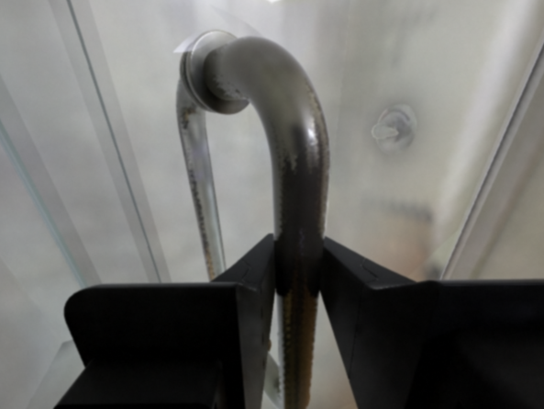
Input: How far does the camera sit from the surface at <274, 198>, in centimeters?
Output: about 7.0 centimeters
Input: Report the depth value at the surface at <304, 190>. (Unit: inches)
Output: about 2.5 inches
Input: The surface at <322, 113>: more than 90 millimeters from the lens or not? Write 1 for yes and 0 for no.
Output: 0
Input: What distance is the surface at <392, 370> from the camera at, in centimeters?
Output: about 4.6 centimeters
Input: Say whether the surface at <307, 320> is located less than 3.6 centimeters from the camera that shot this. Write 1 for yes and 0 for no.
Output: 0
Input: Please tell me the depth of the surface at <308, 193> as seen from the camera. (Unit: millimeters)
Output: about 63 millimeters
